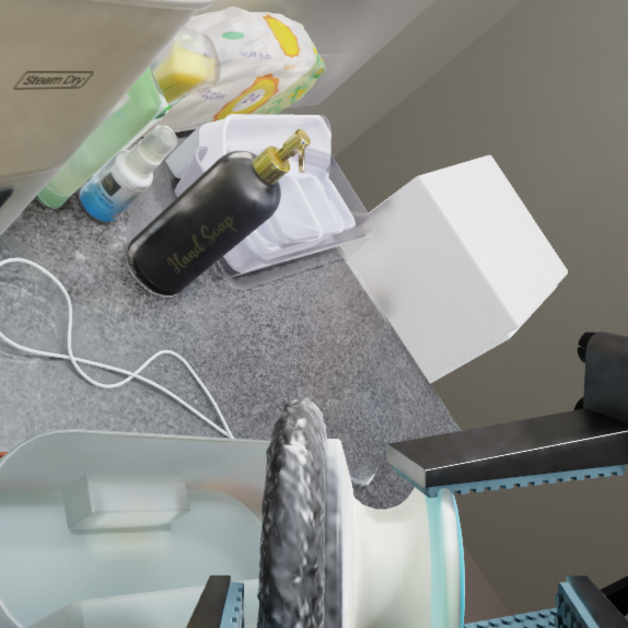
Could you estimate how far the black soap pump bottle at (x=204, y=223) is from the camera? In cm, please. 71.1cm
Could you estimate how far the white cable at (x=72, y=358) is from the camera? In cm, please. 65.2cm
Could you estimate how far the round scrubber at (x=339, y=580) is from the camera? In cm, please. 17.6cm
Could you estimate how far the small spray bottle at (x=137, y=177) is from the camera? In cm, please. 73.5cm
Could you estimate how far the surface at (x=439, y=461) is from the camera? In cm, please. 19.8cm
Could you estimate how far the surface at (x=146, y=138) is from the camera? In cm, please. 72.0cm
